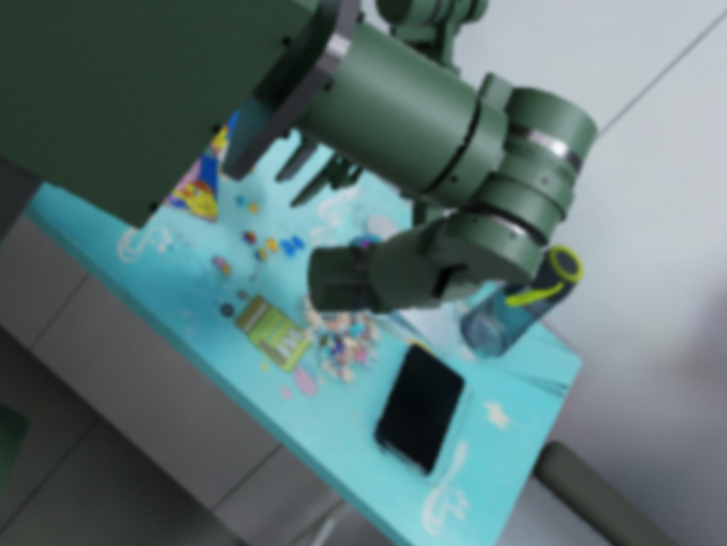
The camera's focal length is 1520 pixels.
farther from camera (point (108, 203) vs point (542, 332)): point (542, 332)
farther from viewpoint point (491, 113) vs the black phone at (415, 439): the black phone at (415, 439)
point (479, 47) z distance from camera: 185 cm
range the black phone at (415, 439) to point (479, 47): 48 cm
measured depth of point (589, 283): 197 cm
